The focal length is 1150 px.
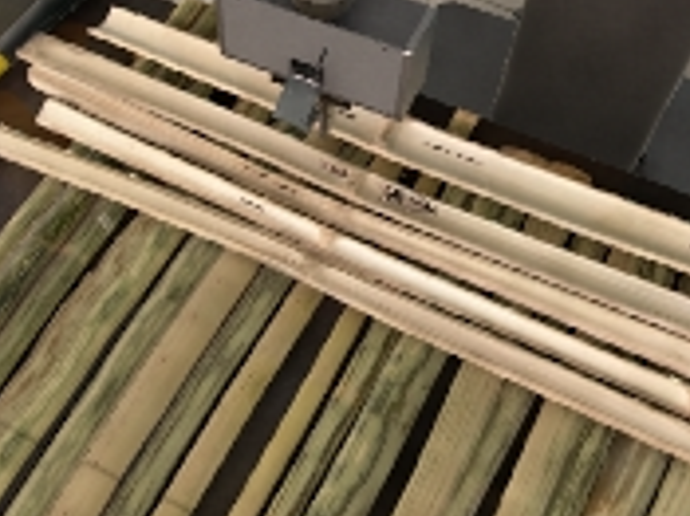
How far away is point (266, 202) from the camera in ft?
3.224

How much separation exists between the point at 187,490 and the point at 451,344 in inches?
9.19

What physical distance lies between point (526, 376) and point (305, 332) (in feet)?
0.568

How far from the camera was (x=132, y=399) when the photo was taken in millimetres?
904

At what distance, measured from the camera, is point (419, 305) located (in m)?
0.944

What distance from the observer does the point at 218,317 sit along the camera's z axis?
940mm

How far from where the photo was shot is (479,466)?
0.896 m

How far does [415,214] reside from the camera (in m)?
0.987

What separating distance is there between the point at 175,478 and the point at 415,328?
22.2cm

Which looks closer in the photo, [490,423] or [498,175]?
[490,423]

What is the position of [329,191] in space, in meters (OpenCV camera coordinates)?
(-0.015, -0.056, 0.998)

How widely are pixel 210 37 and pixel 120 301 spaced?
0.914ft

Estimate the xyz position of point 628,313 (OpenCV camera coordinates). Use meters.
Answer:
(0.211, 0.044, 0.954)

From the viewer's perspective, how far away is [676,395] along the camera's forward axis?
3.035 feet

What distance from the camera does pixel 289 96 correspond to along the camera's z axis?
88.2 centimetres

